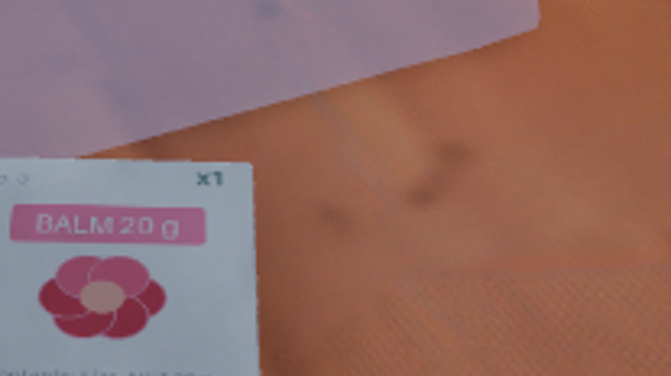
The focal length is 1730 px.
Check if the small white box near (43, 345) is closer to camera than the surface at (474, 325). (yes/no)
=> yes
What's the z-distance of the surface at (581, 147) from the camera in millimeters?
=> around 325 mm
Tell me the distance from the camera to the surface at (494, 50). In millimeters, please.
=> around 342 mm
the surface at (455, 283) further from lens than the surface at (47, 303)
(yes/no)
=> yes
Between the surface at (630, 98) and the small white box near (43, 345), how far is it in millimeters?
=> around 146 mm
